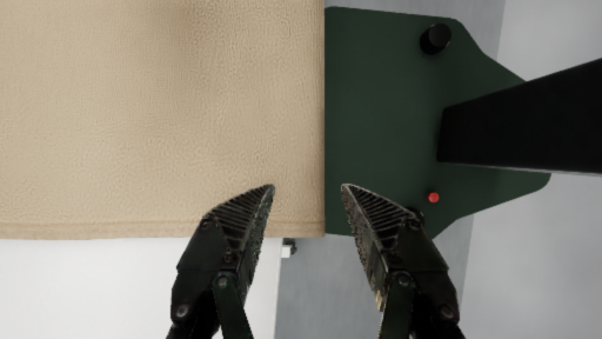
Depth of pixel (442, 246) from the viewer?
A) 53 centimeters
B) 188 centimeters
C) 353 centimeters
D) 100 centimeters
D
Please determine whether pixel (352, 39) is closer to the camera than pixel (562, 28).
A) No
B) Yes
B
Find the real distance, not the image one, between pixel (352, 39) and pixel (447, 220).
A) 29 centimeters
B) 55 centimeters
B
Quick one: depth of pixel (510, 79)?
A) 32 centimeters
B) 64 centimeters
B
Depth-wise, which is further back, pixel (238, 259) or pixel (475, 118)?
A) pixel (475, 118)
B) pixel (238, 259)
A
